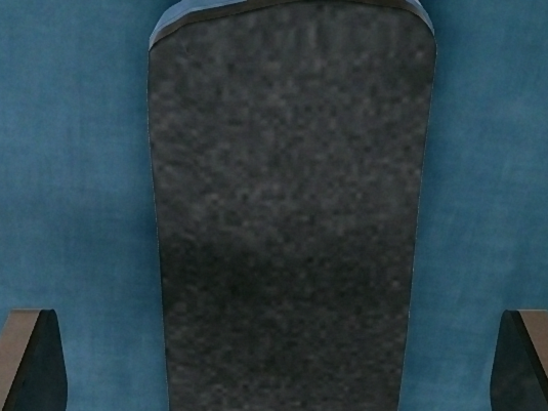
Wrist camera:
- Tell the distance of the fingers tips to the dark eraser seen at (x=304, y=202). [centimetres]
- ~3.2cm.
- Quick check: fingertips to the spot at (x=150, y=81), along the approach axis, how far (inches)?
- ~1.1in.
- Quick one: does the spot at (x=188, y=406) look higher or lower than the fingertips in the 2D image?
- Lower.
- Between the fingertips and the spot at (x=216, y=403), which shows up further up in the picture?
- The fingertips.
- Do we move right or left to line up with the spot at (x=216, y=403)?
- Left.
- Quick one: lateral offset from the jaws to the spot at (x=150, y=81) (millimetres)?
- Left 24mm.
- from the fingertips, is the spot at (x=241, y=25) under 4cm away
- No.
